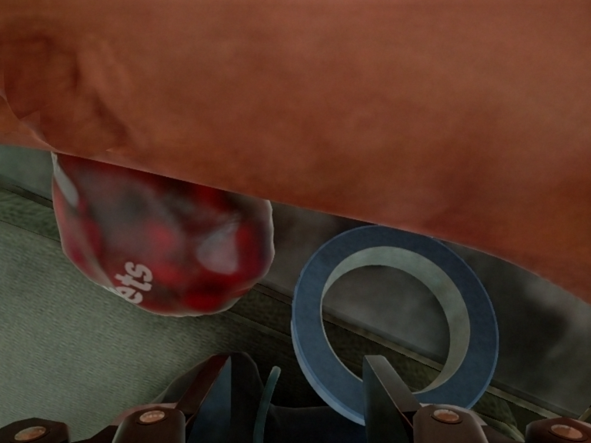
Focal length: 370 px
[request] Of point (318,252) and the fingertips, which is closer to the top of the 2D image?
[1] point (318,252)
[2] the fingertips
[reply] 1
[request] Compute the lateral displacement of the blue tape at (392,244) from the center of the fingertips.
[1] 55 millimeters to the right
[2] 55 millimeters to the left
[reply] 1
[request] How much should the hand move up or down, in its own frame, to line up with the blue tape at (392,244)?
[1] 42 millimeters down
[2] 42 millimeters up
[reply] 2
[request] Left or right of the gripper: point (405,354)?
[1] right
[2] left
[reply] 1
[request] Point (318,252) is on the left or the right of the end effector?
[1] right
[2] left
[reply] 1
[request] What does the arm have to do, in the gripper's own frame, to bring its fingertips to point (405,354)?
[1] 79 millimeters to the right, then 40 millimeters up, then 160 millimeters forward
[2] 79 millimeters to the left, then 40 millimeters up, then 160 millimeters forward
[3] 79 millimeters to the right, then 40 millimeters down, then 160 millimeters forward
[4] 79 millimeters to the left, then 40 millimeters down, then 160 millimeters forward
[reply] 3
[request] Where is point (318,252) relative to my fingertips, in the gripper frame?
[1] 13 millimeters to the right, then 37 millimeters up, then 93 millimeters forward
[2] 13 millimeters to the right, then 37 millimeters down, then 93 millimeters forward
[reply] 1
